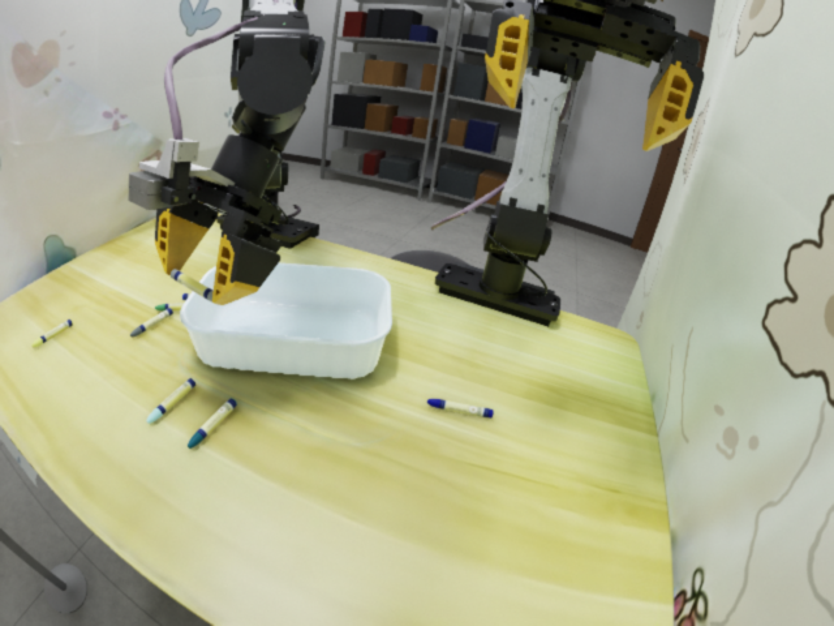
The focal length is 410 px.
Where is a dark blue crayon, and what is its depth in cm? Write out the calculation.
Position in the image: (456, 408)
Endpoints: (427, 401), (493, 414)
Size in pixels = sqrt((493 - 427)^2 + (414 - 401)^2) = 67 px
Physical size ≈ 7.2 cm
Distance from the camera = focal length * physical size / size in pixels = 410 * 7.2 / 67 = 44.1 cm
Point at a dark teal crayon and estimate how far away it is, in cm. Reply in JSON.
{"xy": [218, 419], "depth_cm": 35.7}
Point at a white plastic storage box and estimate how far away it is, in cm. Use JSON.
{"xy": [252, 330], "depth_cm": 48.7}
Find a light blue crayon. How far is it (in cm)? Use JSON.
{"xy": [179, 395], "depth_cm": 37.0}
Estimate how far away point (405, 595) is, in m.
0.254
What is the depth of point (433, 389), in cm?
45.4
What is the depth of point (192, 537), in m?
0.258
